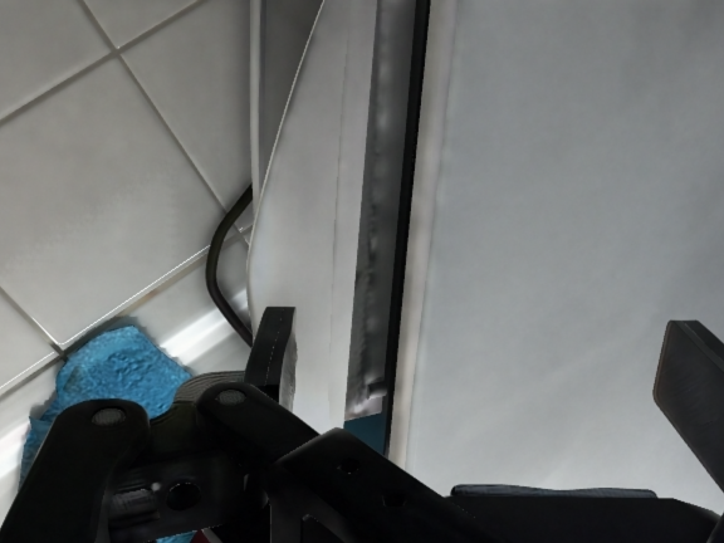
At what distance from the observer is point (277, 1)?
0.920ft

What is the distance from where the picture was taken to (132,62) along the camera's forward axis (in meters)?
0.323

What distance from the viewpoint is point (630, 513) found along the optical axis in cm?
9.5

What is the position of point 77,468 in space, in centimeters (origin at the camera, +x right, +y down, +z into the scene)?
(-3.9, 2.7, 9.5)

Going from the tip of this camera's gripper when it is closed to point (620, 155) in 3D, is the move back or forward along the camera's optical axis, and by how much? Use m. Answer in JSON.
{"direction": "forward", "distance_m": 0.030}

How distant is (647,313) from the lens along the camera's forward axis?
9.29 inches

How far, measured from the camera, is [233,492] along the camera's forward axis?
0.372ft

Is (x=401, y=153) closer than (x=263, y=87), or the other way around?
(x=401, y=153)

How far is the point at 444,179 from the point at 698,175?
0.095 meters

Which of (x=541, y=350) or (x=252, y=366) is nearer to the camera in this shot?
(x=252, y=366)

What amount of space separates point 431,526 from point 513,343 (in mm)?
139

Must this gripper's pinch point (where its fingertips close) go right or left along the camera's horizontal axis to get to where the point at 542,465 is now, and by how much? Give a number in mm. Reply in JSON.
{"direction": "right", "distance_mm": 36}

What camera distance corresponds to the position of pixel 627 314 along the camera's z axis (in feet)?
0.761

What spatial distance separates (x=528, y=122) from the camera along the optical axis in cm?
18.5

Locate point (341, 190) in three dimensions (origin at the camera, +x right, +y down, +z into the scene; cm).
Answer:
(-0.5, -2.1, 18.0)

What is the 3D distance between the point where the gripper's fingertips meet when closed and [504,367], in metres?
0.049

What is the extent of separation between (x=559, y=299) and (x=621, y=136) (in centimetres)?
5.2

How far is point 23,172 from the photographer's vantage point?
1.056 feet

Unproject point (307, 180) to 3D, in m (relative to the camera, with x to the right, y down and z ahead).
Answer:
(-0.014, -0.023, 0.176)

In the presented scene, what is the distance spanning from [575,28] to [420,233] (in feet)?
0.220

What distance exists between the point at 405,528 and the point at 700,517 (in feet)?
0.145

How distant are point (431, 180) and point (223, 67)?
0.198m

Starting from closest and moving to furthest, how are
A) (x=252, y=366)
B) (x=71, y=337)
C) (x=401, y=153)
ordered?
(x=252, y=366)
(x=401, y=153)
(x=71, y=337)

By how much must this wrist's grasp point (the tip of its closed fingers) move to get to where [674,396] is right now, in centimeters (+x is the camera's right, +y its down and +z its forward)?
(4.3, 1.4, -1.9)

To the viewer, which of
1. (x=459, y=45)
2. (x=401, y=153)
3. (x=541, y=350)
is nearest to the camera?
(x=459, y=45)

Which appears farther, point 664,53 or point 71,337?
point 71,337

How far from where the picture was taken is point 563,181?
7.80 inches
